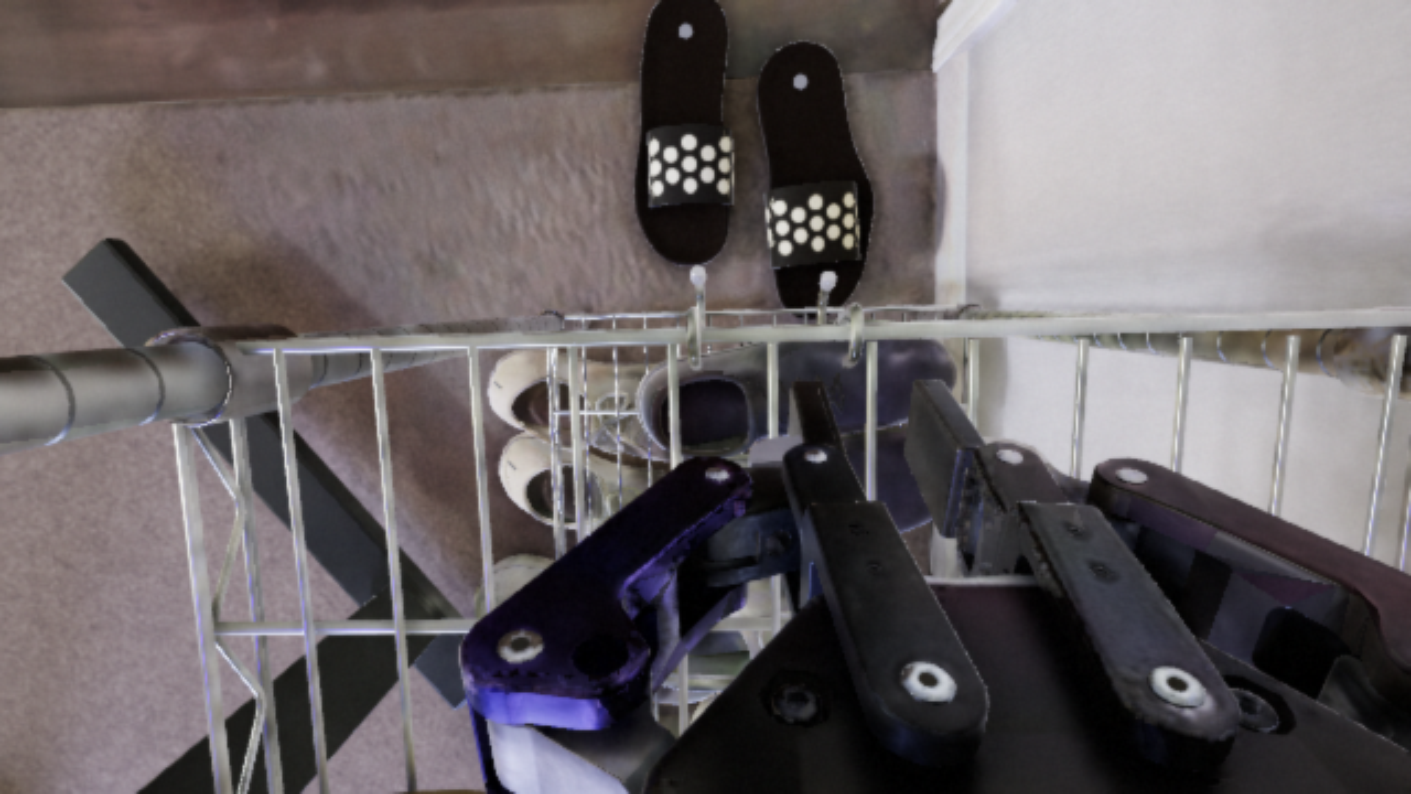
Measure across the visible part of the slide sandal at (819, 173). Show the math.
Real span ≈ 10.5 cm
Endpoints: (769, 178), (866, 170)
Apparent span = sqrt((866 - 769)^2 + (178 - 170)^2) = 97 px
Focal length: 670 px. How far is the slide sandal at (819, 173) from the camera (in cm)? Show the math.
Depth = focal length * real span / apparent span = 670 * 10.5 / 97 = 72.5 cm
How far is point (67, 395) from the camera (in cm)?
15.4
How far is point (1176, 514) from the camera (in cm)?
10.7
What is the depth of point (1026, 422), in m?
0.576
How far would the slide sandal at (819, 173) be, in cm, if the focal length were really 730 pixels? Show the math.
Depth = focal length * real span / apparent span = 730 * 10.5 / 97 = 79.0 cm
